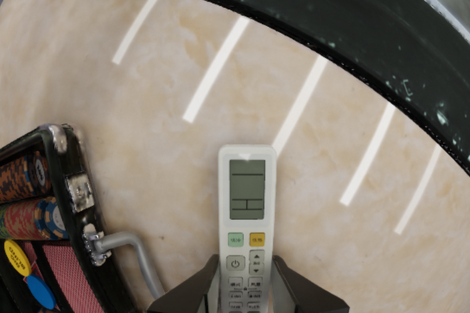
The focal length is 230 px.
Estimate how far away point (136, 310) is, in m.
0.168
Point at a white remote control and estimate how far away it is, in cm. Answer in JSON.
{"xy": [238, 223], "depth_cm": 14.0}
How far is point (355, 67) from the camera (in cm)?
15.6
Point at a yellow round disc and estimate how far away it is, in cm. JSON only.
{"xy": [22, 268], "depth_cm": 16.0}
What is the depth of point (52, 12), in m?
0.163
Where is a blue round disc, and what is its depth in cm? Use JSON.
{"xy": [42, 298], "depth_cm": 16.3}
